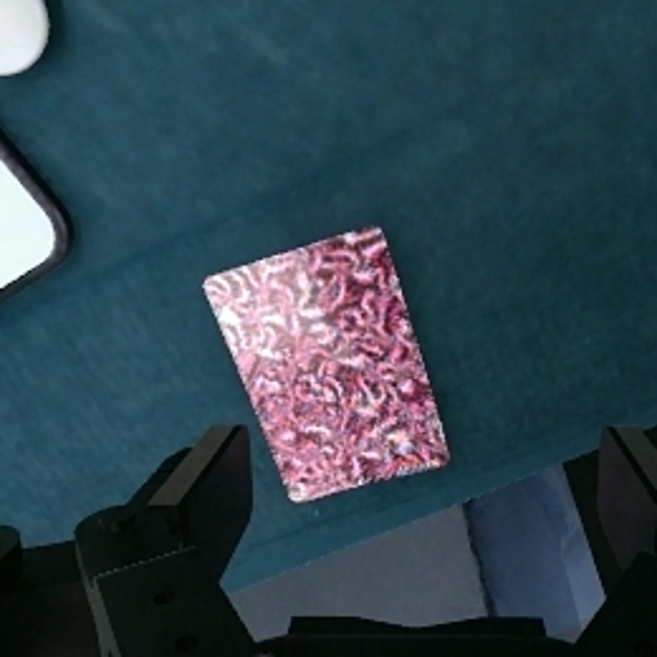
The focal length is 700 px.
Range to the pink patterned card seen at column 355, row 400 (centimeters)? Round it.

Somewhere near 24 cm.

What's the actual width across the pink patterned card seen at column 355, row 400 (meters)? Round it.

About 0.06 m, judging by the image.

